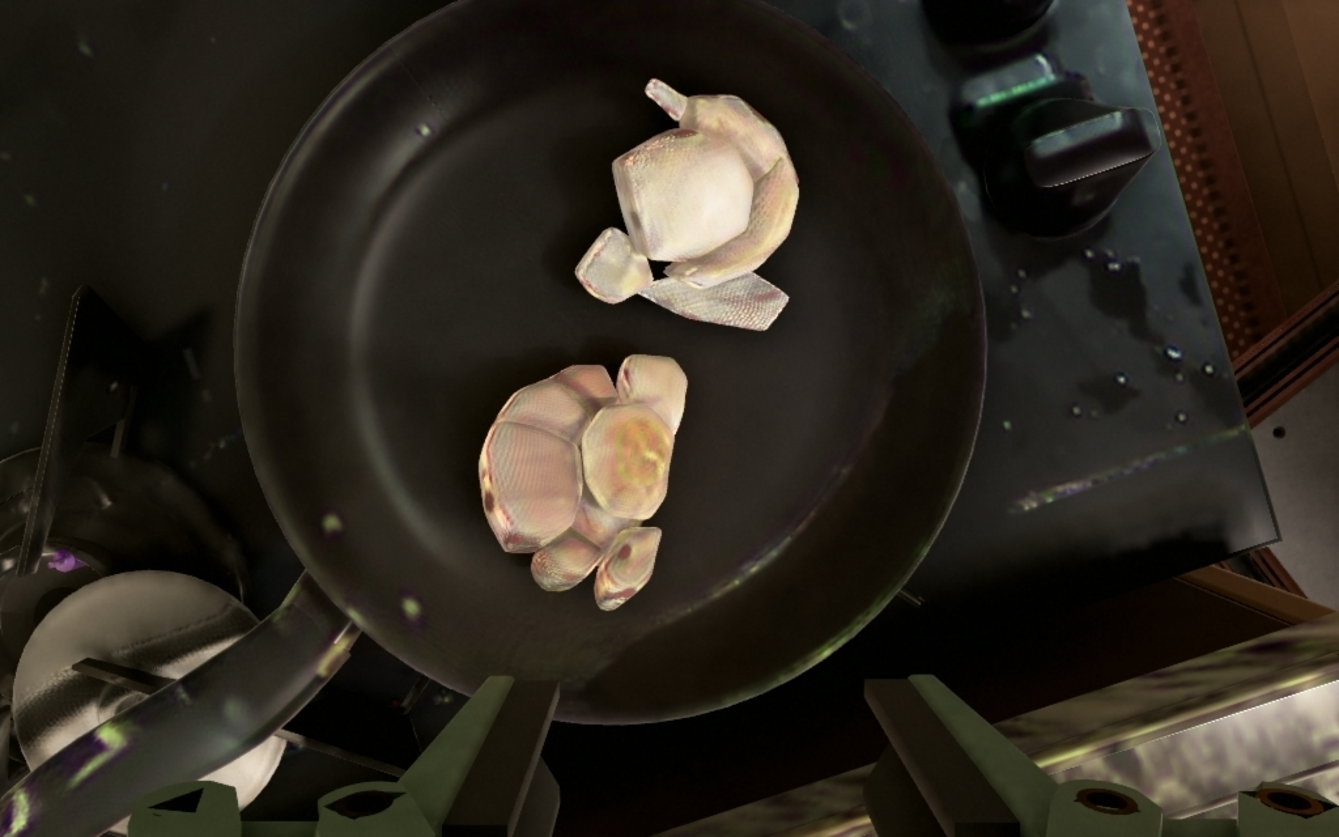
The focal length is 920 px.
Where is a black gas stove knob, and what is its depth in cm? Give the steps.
Pixel: (1034, 148)
Edges: (1013, 113), (1117, 198)
Apparent size = sqrt((1117 - 1013)^2 + (198 - 113)^2) = 134 px
True size: about 4.1 cm
Distance from the camera = focal length * true size / apparent size = 920 * 4.1 / 134 = 28.1 cm
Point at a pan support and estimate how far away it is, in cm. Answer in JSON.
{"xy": [90, 386], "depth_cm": 27.1}
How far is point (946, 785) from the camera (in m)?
0.115
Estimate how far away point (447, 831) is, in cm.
10.5
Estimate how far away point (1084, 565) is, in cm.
29.8
